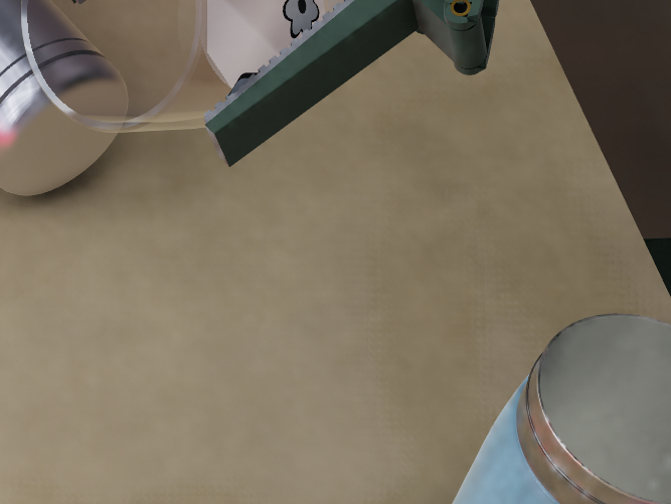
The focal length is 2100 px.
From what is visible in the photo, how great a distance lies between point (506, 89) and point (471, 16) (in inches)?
12.94

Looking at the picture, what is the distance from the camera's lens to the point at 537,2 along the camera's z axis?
180.2 centimetres

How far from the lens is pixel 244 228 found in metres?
0.840

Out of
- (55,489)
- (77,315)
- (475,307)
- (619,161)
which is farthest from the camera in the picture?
(619,161)

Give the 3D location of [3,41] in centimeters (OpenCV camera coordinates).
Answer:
(-12.4, -7.8, 78.6)

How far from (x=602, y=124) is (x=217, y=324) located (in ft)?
3.152

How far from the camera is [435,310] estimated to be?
2.747 ft

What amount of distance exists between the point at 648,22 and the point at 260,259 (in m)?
1.056

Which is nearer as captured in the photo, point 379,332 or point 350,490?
point 350,490

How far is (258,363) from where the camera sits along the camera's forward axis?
796 millimetres

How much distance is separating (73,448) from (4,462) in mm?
26

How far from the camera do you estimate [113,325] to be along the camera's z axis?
790mm

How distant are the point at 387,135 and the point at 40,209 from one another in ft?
0.530

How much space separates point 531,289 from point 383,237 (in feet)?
0.210

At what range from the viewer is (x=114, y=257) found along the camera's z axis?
31.99 inches

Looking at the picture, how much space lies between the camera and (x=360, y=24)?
0.621 metres

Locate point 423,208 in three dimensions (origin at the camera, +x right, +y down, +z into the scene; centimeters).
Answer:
(3.6, -1.8, 87.4)

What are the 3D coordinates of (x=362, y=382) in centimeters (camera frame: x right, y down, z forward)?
(1.0, 5.0, 80.3)

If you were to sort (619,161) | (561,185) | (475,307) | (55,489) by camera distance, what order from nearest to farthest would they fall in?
(55,489), (475,307), (561,185), (619,161)

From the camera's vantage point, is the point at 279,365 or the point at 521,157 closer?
the point at 279,365

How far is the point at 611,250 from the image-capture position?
34.89 inches

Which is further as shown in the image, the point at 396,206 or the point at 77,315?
the point at 396,206

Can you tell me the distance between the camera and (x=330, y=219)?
0.856 metres
